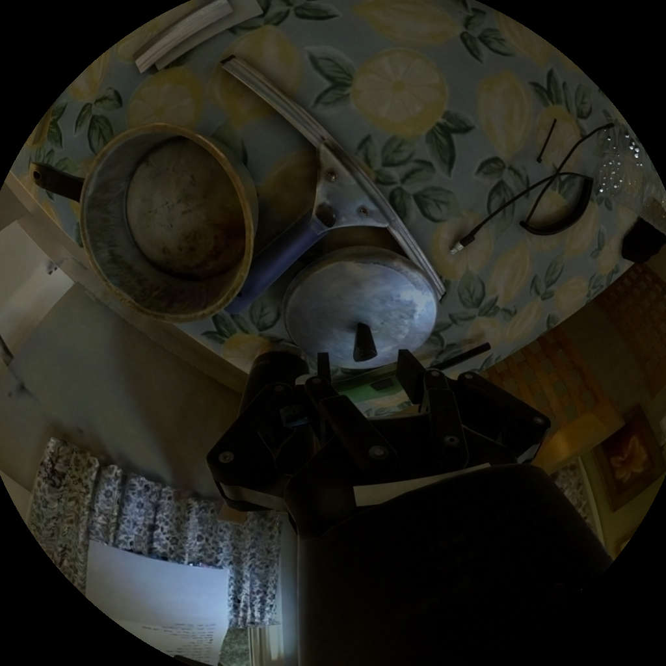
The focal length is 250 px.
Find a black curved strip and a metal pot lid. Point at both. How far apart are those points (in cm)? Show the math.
Black curved strip: at (581, 203), depth ≈ 15.4 cm
Metal pot lid: at (372, 289), depth ≈ 20.7 cm
Offset across the image ≈ 27.5 cm
Depth offset = 20.7 - 15.4 = 5.3 cm
Distance = √(offset across the image² + depth offset²) = √(27.5² + 5.3²) = 28.0 cm
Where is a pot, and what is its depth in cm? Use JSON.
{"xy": [199, 226], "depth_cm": 18.8}
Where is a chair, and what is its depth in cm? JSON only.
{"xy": [610, 313], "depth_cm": 52.7}
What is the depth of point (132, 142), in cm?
9.8
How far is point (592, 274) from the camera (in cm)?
22.7
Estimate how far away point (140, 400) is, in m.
0.931
